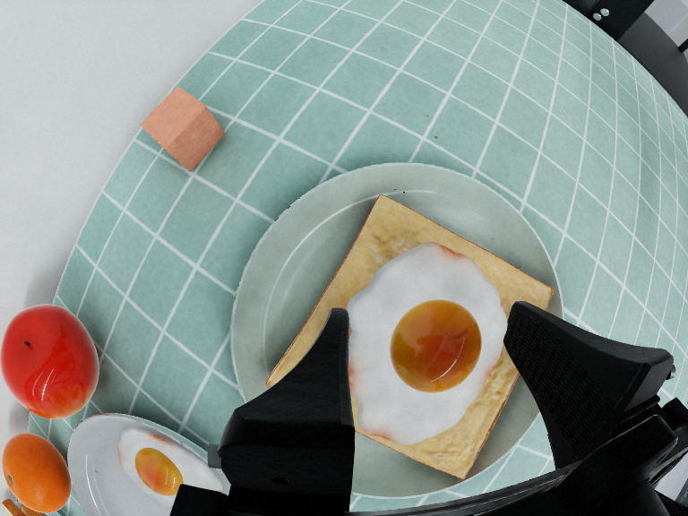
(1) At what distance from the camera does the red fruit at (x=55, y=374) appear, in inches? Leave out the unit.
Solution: 4.0
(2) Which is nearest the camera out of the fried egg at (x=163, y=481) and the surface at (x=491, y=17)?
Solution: fried egg at (x=163, y=481)
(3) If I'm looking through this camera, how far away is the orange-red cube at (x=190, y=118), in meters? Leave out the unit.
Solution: 0.143
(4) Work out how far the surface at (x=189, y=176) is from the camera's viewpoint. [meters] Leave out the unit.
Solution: 0.175
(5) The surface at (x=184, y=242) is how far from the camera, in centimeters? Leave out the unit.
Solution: 16.9
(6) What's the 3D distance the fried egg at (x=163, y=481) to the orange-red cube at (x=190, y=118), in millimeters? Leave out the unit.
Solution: 219
